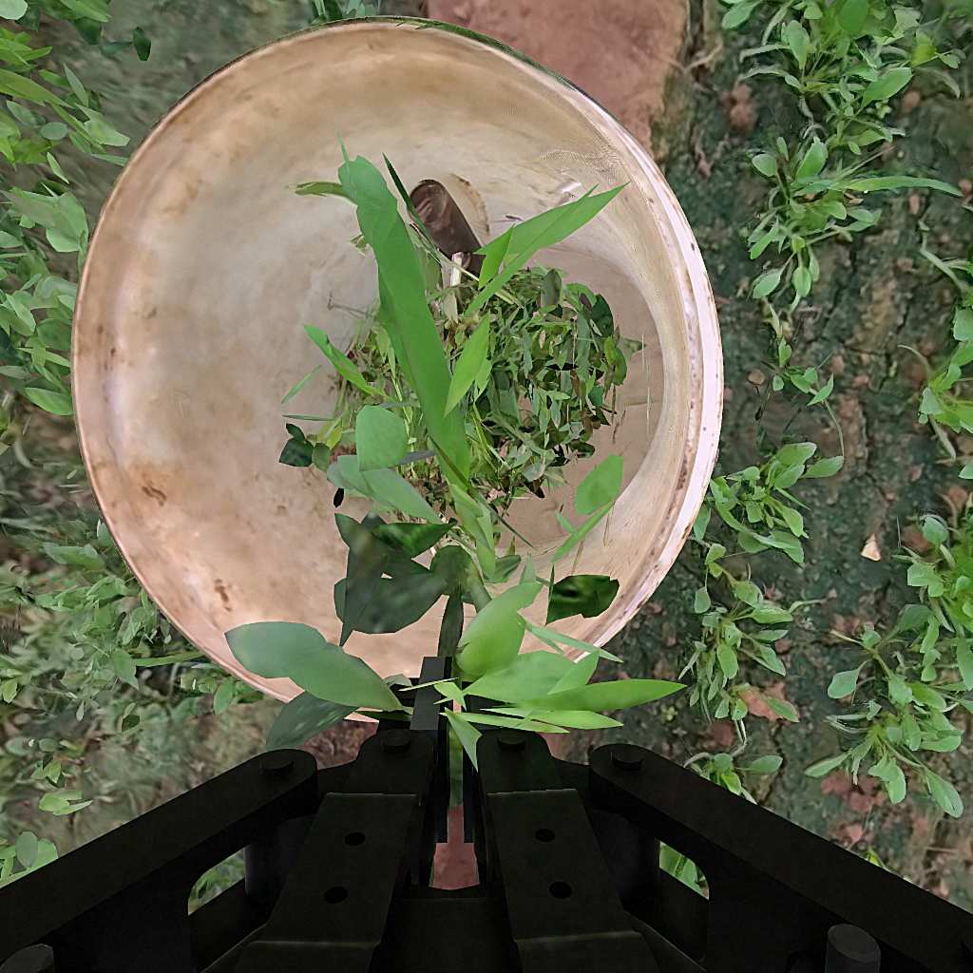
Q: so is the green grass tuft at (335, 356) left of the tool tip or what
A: Yes
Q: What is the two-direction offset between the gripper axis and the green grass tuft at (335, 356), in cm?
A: left 7.8, up 9.5
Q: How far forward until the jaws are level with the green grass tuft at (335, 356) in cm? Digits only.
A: 27.9
